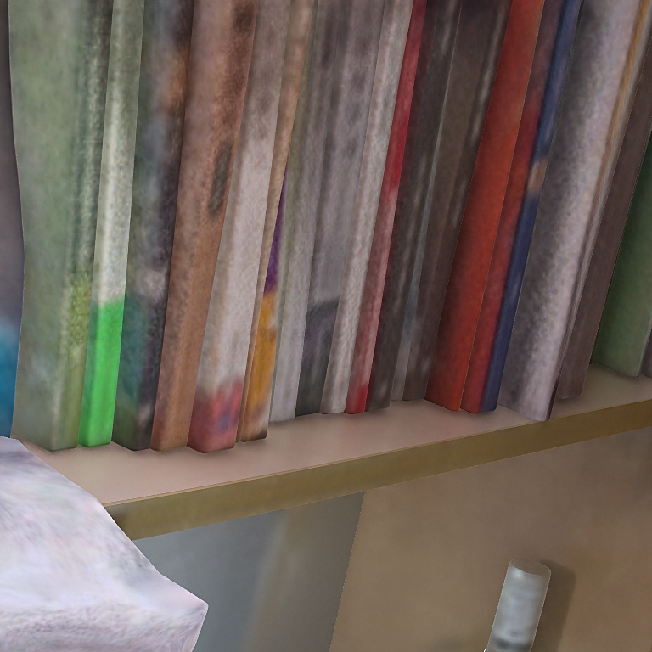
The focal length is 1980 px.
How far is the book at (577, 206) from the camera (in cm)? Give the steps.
Physical size ≈ 3.7 cm
Edge pixels: (541, 199), (603, 212)
Size in pixels = √((603 - 541)² + (212 - 199)²) = 63 px
Distance = focal length × physical size / size in pixels = 1980 × 3.7 / 63 = 116.3 cm
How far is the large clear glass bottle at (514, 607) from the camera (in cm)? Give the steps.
Physical size ≈ 3.1 cm
Edge pixels: (498, 603), (540, 615)
Size in pixels = √((540 - 498)² + (615 - 603)²) = 44 px
Distance = focal length × physical size / size in pixels = 1980 × 3.1 / 44 = 139.5 cm
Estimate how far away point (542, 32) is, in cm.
110.4
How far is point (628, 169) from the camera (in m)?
1.210
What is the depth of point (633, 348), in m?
1.334
